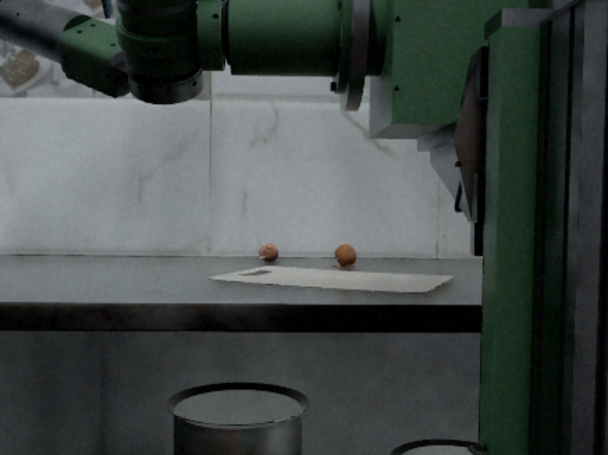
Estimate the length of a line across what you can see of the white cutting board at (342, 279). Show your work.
True size: about 30.9 cm
Endpoints: (229, 273), (439, 285)
Size in pixels = sqrt((439 - 229)^2 + (285 - 273)^2) = 210 px
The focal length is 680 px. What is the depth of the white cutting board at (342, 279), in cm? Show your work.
Distance from the camera = focal length * true size / size in pixels = 680 * 30.9 / 210 = 100.1 cm
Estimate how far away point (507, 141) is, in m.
0.544
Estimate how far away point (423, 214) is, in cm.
135.3
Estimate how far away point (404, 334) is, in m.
1.365
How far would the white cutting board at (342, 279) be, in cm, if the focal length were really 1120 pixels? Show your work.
Distance from the camera = focal length * true size / size in pixels = 1120 * 30.9 / 210 = 164.8 cm
